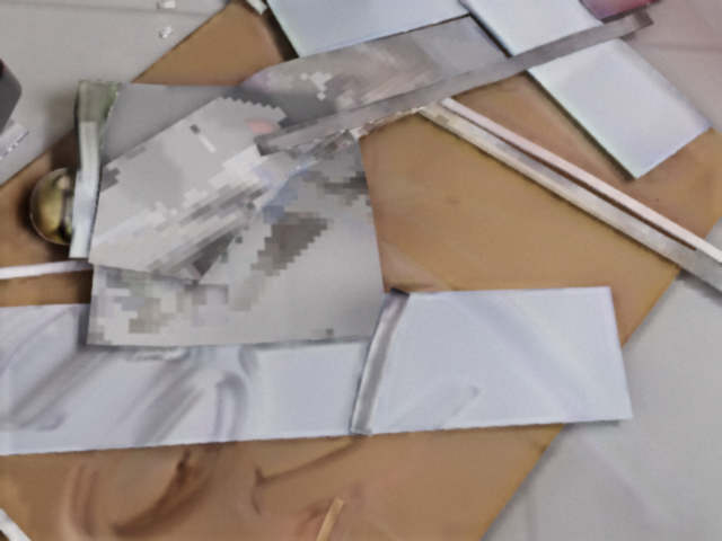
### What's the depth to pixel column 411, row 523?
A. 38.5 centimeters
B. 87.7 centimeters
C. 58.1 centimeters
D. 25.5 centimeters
A

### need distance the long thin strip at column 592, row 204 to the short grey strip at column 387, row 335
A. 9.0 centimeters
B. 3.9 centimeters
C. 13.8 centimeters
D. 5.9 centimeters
C

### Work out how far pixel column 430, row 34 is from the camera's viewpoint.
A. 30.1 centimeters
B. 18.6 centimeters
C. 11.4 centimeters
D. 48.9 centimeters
D

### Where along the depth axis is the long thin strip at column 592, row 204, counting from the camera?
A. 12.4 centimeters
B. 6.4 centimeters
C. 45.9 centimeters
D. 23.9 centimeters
C

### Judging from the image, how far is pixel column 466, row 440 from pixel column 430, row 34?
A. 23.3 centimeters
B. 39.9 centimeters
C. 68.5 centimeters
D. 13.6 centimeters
A

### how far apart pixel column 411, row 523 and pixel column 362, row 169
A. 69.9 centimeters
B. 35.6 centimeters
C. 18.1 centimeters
C

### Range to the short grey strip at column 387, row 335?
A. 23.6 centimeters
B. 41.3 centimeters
B

